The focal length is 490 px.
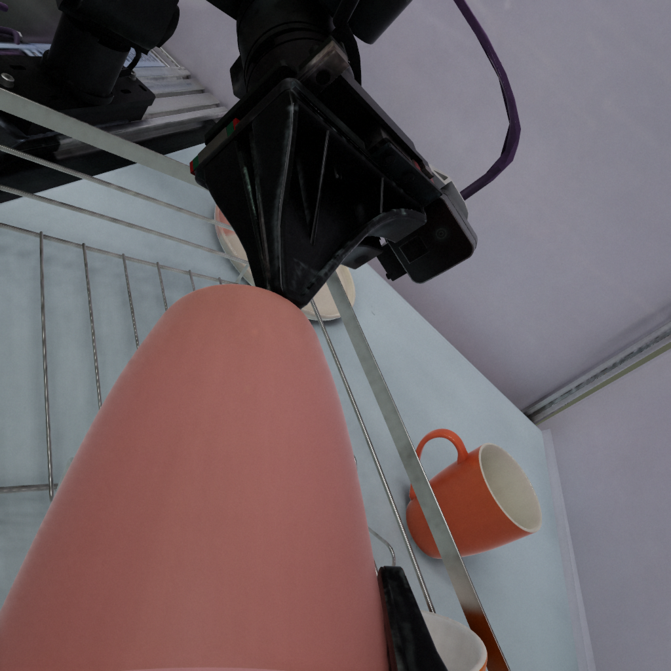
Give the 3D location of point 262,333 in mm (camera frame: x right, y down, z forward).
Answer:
(-19, 0, 127)

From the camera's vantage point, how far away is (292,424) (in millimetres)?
105

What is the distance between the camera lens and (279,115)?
176mm

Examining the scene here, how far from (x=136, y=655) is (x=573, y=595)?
65.8 centimetres

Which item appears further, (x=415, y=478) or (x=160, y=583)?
(x=415, y=478)

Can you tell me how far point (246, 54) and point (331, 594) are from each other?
0.851 ft

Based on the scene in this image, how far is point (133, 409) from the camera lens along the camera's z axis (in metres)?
0.10

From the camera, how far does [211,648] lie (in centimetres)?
6.8

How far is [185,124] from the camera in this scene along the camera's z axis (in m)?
0.69

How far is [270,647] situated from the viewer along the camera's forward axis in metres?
0.07

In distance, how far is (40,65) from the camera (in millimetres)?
468

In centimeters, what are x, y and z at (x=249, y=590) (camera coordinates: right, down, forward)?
(-1.3, 3.9, 7.5)

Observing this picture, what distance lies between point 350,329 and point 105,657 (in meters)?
0.34

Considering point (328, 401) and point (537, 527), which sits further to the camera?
point (537, 527)

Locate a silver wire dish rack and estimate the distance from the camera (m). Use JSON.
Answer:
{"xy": [447, 551], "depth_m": 0.313}

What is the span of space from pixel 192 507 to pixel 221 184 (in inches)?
5.51

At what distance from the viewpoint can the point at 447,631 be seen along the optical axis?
0.29 m

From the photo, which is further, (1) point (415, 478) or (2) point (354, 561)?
(1) point (415, 478)

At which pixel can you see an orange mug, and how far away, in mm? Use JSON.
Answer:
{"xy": [481, 495], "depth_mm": 406}
